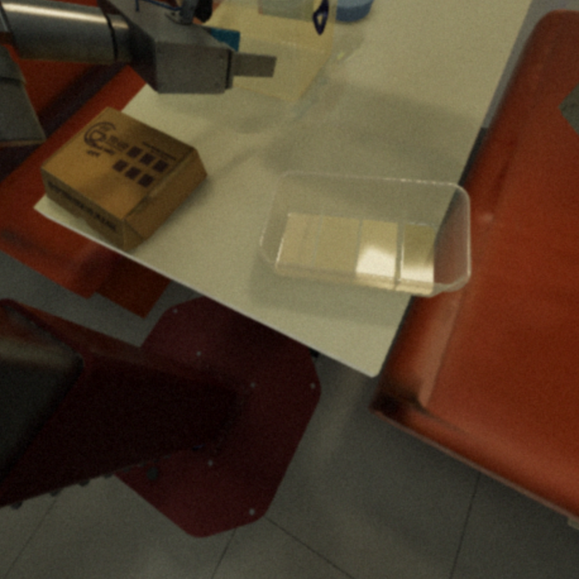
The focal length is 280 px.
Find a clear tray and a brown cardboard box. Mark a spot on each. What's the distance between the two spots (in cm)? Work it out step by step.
Clear tray: pixel (328, 216), depth ~ 40.0 cm
Brown cardboard box: pixel (125, 180), depth ~ 40.1 cm
Offset across the image ~ 29.1 cm
Depth offset = 40.1 - 40.0 = 0.1 cm
Straight-line distance = sqrt(offset across the image**2 + depth offset**2) = sqrt(29.1**2 + 0.1**2) = 29.1 cm
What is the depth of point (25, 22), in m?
0.243
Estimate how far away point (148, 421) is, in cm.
36.8
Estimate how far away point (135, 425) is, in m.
0.344
